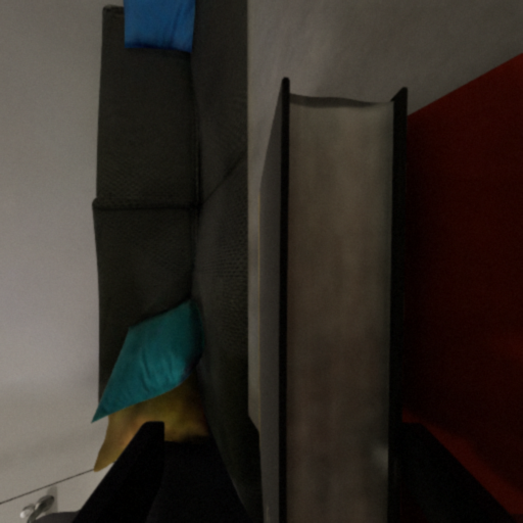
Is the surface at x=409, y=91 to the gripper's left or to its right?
right
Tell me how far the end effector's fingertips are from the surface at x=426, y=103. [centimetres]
18.7 centimetres
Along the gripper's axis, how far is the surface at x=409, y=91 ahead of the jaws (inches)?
1.6 inches
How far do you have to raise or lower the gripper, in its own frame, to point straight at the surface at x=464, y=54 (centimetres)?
up by 17.5 centimetres
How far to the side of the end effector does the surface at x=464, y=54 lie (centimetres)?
right by 9.7 centimetres
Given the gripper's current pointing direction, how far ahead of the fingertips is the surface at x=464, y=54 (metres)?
0.018 metres
